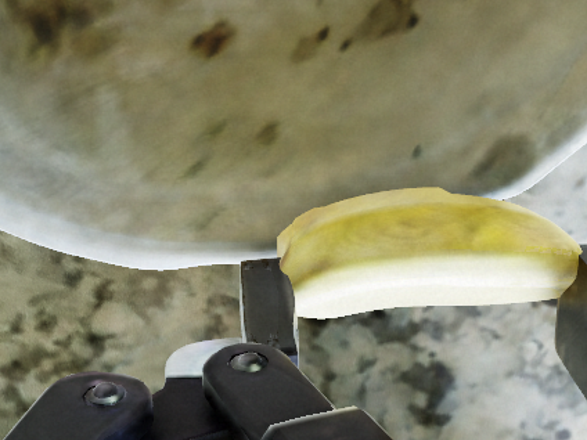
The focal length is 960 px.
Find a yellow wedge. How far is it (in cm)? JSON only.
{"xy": [474, 241], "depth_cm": 15.6}
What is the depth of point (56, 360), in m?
0.261
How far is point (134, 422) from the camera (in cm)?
11.6
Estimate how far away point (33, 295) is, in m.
0.253
